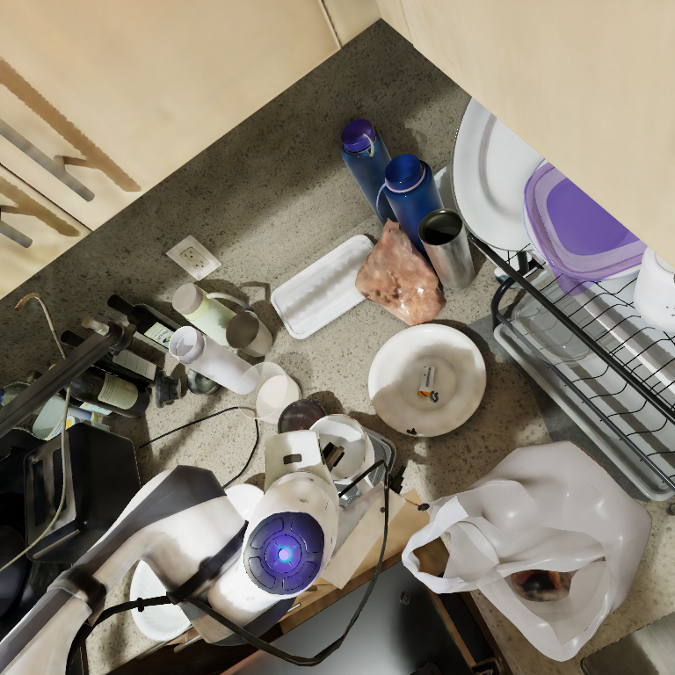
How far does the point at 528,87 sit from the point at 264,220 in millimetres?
796

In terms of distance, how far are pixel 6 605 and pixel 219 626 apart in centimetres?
92.6

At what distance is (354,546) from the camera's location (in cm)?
58.6

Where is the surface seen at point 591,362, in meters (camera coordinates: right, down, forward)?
(0.441, 0.043, 0.838)

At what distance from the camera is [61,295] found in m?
1.02

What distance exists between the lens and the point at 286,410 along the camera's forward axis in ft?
3.29

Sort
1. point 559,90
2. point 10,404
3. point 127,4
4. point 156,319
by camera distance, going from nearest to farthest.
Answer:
point 559,90
point 127,4
point 10,404
point 156,319

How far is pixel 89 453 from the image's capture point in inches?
40.34

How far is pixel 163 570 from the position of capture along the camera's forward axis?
455 mm

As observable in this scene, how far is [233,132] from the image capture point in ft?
2.93

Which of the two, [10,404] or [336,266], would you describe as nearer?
[10,404]

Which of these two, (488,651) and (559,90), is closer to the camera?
(559,90)

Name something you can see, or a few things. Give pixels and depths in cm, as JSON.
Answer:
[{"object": "white plate", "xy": [395, 365], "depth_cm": 98.7}, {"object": "black dish rack", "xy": [542, 300], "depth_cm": 59.2}, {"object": "dark glass bottle", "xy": [89, 386], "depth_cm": 107.9}, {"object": "white plastic bag", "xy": [543, 503], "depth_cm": 71.6}]

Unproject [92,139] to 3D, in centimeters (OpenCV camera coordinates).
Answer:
(-26.0, -21.1, 51.4)

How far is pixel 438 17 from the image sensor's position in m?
0.41

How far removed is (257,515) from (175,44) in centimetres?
46.2

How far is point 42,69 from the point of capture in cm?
45.1

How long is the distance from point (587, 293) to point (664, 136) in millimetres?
437
